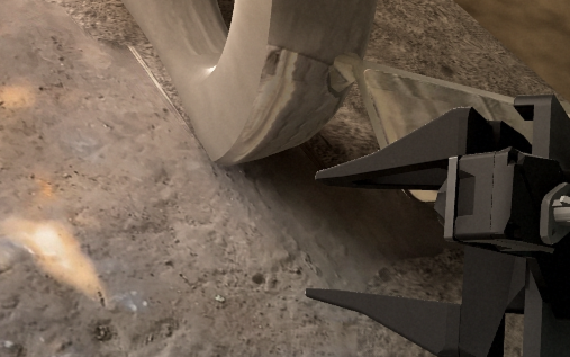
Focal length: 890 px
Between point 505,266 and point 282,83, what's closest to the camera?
From the camera's viewpoint, the closer of point 505,266 and point 282,83 is point 505,266.
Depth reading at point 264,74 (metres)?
The scene depth at point 264,74 is 0.743 meters.
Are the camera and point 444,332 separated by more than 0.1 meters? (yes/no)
yes
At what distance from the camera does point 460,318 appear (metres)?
The scene depth at point 460,318 is 0.315 meters.
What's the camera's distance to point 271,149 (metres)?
Judging by eye, point 271,149 is 0.857 meters from the camera.
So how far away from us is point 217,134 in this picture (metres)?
From the lens, point 217,134 is about 0.854 meters away.
